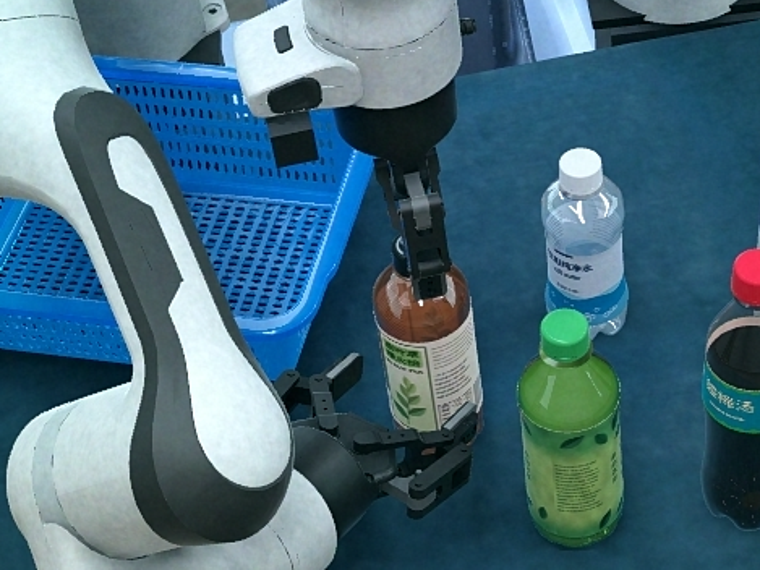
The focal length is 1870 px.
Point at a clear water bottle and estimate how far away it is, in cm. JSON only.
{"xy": [571, 261], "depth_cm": 133.8}
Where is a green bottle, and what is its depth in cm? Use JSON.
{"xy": [561, 449], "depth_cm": 119.4}
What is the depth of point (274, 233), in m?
1.504
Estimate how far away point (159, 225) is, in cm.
101.4
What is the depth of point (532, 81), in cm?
161.0
